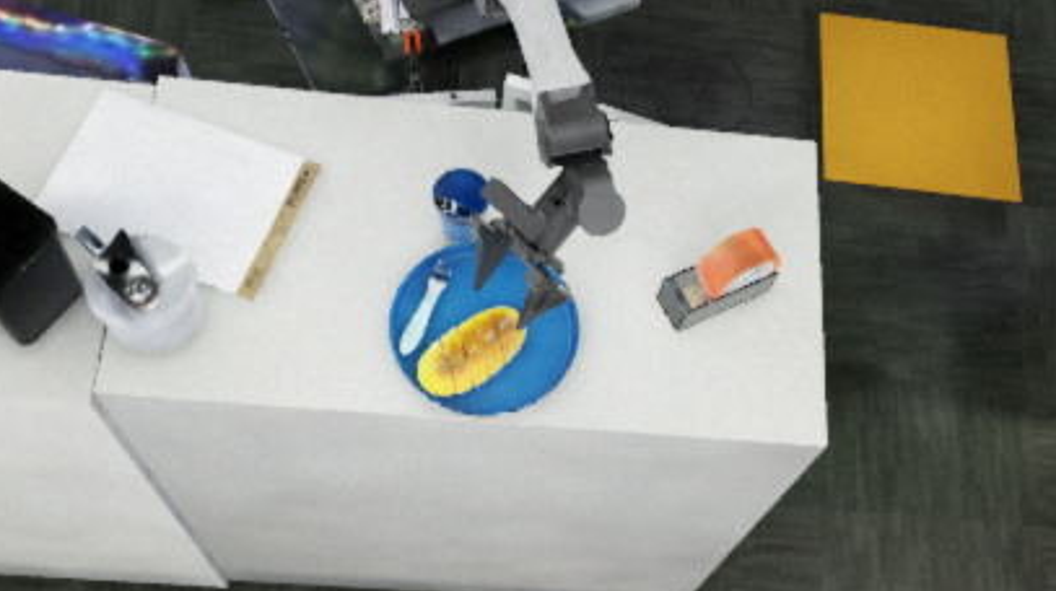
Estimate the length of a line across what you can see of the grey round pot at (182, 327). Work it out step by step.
True size ≈ 10.1 cm
Opposite edges: (122, 343), (202, 311)
Apparent size = √((202 - 122)² + (343 - 311)²) = 86 px
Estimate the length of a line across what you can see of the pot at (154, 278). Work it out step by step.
True size ≈ 12.6 cm
Opposite edges: (86, 278), (196, 278)
Apparent size = 196 - 86 = 110 px
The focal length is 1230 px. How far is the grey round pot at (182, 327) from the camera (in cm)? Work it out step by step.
Depth = focal length × true size / apparent size = 1230 × 10.1 / 86 = 144.5 cm
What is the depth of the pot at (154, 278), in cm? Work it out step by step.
Depth = focal length × true size / apparent size = 1230 × 12.6 / 110 = 140.9 cm
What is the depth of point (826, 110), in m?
3.07
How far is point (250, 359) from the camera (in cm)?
153.1
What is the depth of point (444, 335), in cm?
154.7
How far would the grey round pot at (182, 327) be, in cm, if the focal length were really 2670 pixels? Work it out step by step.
Depth = focal length × true size / apparent size = 2670 × 10.1 / 86 = 313.6 cm
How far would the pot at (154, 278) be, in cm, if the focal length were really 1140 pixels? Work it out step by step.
Depth = focal length × true size / apparent size = 1140 × 12.6 / 110 = 130.6 cm
